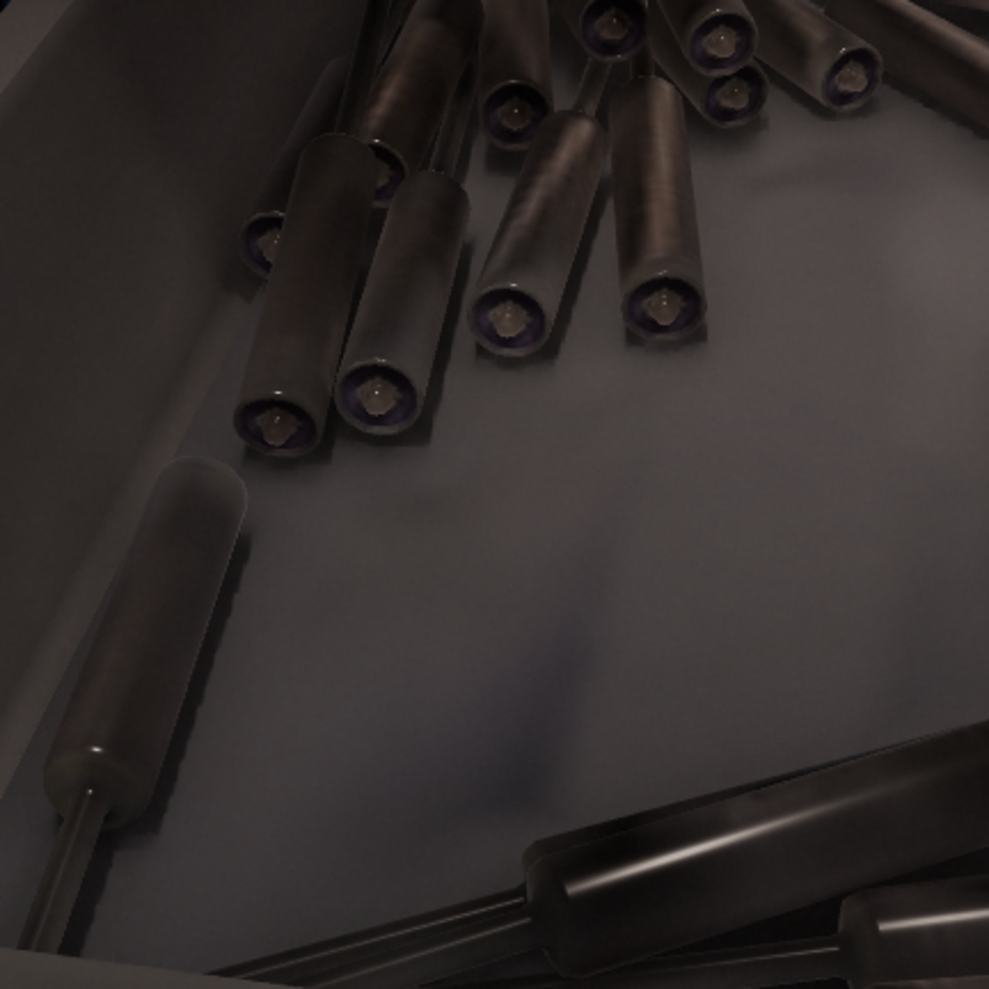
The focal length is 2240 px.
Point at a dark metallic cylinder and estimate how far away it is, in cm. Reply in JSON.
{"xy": [752, 871], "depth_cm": 18.6}
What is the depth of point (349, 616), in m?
0.24
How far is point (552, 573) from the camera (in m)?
0.24
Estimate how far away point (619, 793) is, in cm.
21.6
